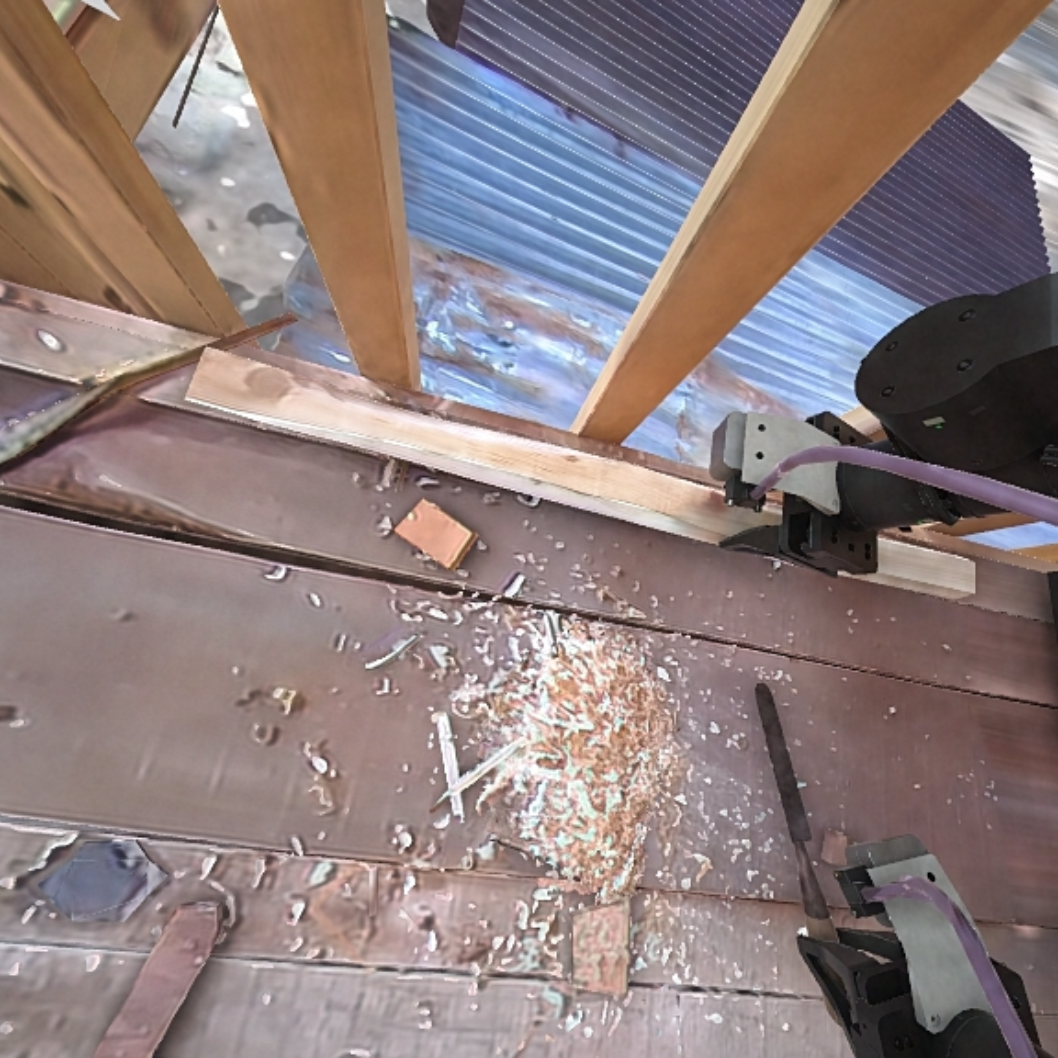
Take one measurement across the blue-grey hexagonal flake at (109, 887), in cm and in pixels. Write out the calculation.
Actual size ≈ 5.1 cm
Edges: (77, 853), (132, 911)
Size in the image = √((132 − 77)² + (911 − 853)²) = 80 px
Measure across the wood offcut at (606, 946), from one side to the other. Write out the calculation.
Actual size ≈ 4.5 cm
Edges: (571, 945), (629, 947)
Size in the image = √((629 − 571)² + (947 − 945)²) = 58 px
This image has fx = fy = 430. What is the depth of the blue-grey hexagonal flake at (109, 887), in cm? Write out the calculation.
Depth = focal length × actual size ÷ size in the image = 430 × 5.1 ÷ 80 = 27.4 cm
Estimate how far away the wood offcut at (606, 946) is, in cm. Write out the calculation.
Depth = focal length × actual size ÷ size in the image = 430 × 4.5 ÷ 58 = 33.4 cm
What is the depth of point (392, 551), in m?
0.354
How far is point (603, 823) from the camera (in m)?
0.329
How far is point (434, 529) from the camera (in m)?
0.351
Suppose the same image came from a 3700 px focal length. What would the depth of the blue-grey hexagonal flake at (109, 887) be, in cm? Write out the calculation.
Depth = focal length × actual size ÷ size in the image = 3700 × 5.1 ÷ 80 = 235.9 cm
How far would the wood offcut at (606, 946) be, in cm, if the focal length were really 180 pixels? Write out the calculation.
Depth = focal length × actual size ÷ size in the image = 180 × 4.5 ÷ 58 = 14.0 cm
